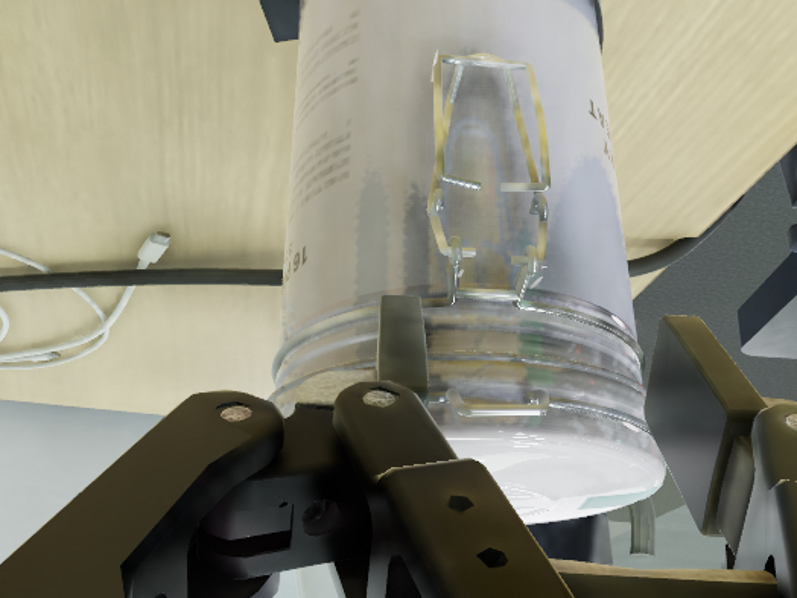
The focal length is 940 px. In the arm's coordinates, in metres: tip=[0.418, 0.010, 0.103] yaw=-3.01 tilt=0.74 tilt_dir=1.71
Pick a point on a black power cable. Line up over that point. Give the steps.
Black power cable: at (104, 280)
Going straight down, the gripper lands at: (526, 187)
Offset right in the image ≈ -0.169 m
Offset up in the image ≈ -0.296 m
Image right, in the arm's axes = (cos(yaw), sin(yaw)) = (cos(-3.01), sin(-3.01)) = (-0.991, -0.131)
Image up, in the arm's axes = (-sin(yaw), cos(yaw)) = (0.131, -0.991)
Move = offset right * image right + offset up * image up = -0.169 * (-0.991, -0.131) + (-0.296) * (0.131, -0.991) = (0.129, 0.315) m
New position = tip + move = (0.418, 0.010) + (0.129, 0.315) = (0.547, 0.325) m
Distance to move = sqrt(0.129^2 + 0.315^2) = 0.340 m
Lined up to begin with (within 0.02 m)? 0.340 >= 0.02, so no
